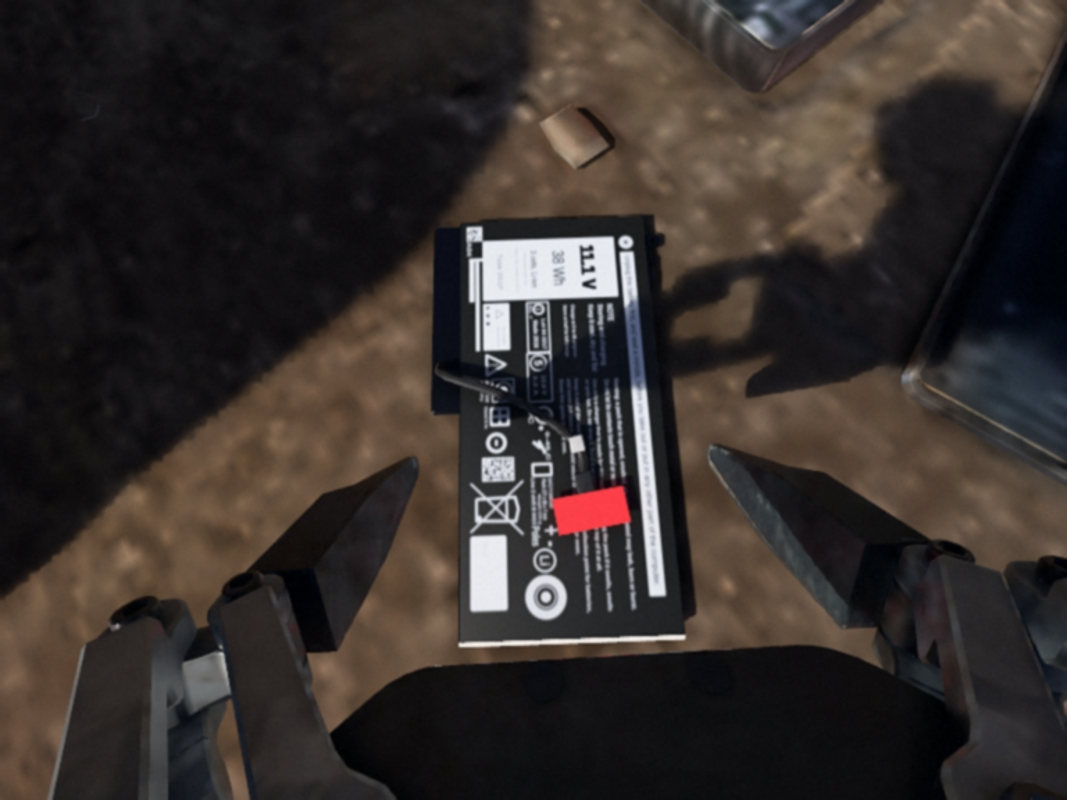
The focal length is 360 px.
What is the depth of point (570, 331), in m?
0.157
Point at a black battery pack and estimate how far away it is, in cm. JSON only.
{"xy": [596, 345], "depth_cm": 15.5}
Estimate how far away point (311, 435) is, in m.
0.156
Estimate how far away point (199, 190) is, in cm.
17.9
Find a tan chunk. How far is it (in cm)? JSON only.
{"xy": [570, 136], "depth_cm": 17.5}
